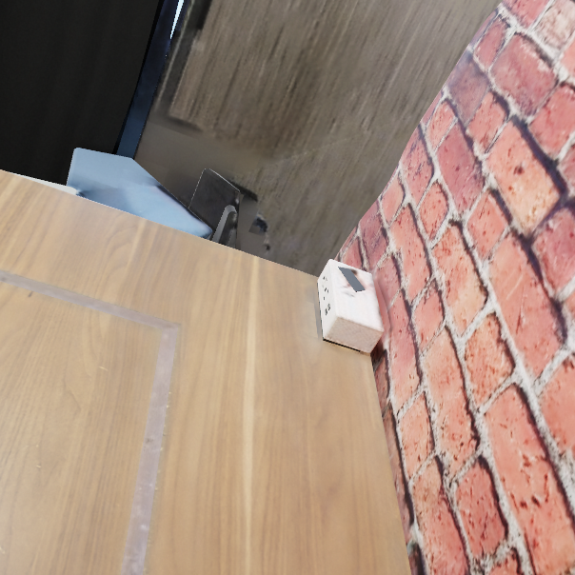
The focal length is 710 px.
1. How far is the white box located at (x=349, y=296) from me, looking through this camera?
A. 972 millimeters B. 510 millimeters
A.
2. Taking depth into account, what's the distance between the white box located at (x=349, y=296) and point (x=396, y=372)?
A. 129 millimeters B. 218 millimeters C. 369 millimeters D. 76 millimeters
A.
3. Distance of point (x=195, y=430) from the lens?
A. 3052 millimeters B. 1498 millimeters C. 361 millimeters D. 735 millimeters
D.
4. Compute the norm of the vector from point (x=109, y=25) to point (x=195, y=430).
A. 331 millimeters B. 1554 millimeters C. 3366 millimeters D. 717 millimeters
B.
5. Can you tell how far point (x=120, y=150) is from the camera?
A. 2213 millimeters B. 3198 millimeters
A.
